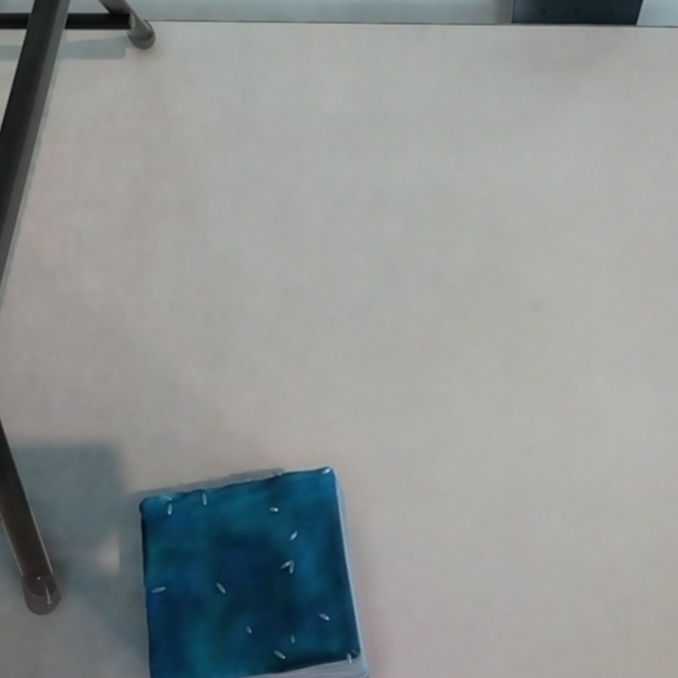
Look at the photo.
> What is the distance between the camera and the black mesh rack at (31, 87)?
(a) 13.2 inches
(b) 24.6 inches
a
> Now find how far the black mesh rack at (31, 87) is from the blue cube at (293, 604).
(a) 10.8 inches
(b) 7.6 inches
b
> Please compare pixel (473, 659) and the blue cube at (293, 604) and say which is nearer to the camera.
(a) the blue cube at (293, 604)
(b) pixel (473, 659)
a
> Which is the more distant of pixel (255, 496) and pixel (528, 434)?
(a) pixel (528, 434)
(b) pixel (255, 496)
a
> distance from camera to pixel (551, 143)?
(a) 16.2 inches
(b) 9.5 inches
a
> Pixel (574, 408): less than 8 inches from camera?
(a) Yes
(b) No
b
